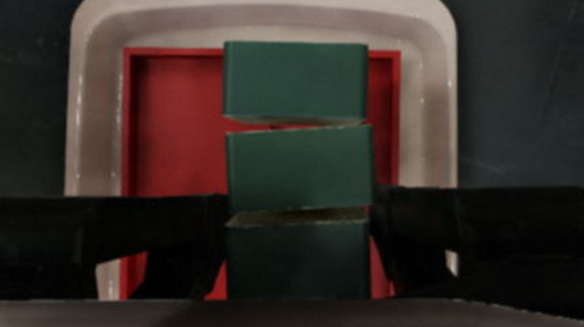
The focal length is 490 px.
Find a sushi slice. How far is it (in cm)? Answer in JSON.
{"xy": [282, 169], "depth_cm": 11.8}
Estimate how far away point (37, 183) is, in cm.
20.1
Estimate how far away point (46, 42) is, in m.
0.201
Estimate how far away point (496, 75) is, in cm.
19.8
